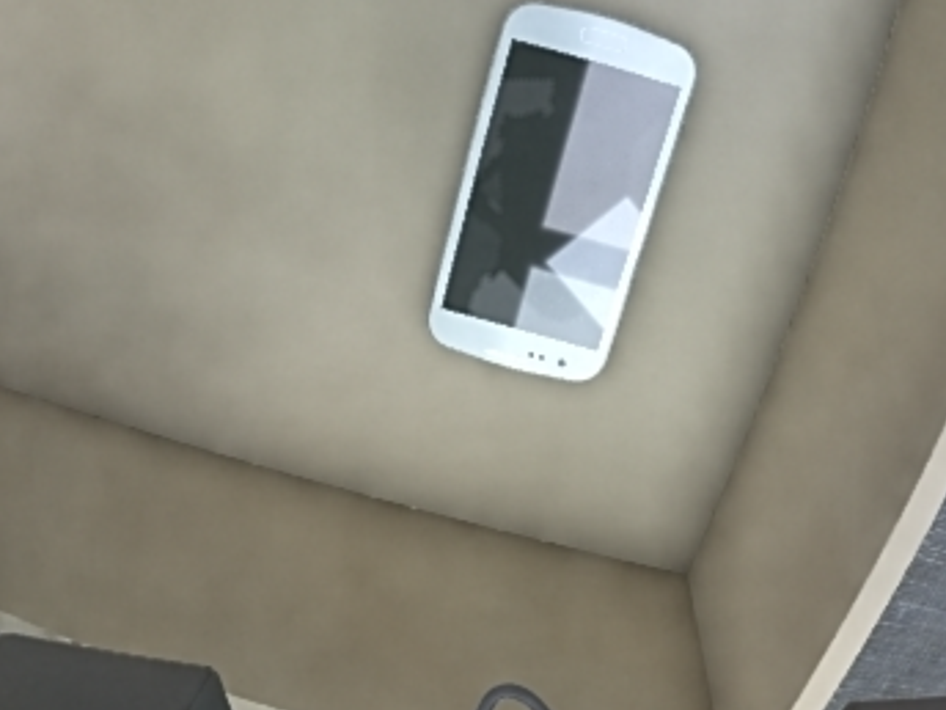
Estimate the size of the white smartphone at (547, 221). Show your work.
Actual size ~ 12.8 cm
Endpoints: (503, 365), (610, 16)
Size in pixels = sqrt((610 - 503)**2 + (365 - 16)**2) = 365 px
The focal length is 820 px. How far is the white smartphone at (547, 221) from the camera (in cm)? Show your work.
Depth = focal length * actual size / size in pixels = 820 * 12.8 / 365 = 28.8 cm
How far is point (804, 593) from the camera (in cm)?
22.6
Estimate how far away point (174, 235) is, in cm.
29.2
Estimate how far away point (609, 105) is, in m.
0.26
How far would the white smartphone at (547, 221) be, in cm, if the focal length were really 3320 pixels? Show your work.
Depth = focal length * actual size / size in pixels = 3320 * 12.8 / 365 = 116.4 cm
